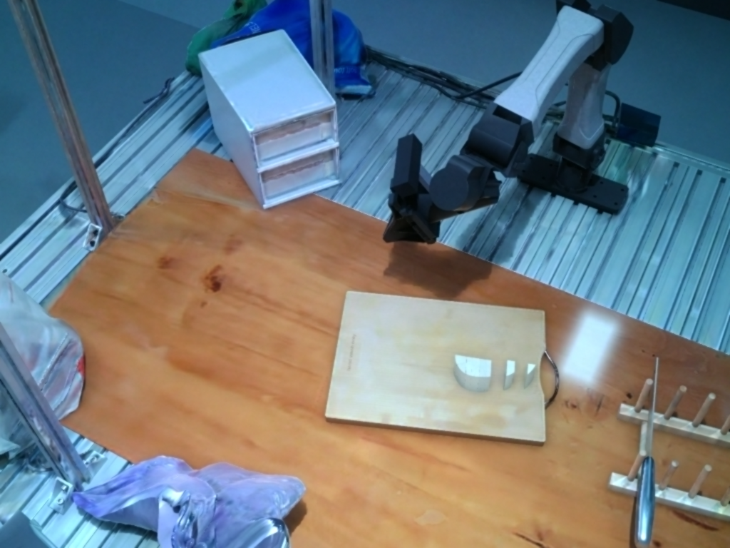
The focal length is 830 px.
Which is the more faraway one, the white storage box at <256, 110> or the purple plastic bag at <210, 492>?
the white storage box
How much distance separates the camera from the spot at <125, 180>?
1.59 metres
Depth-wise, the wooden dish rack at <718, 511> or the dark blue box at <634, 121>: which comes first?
the wooden dish rack
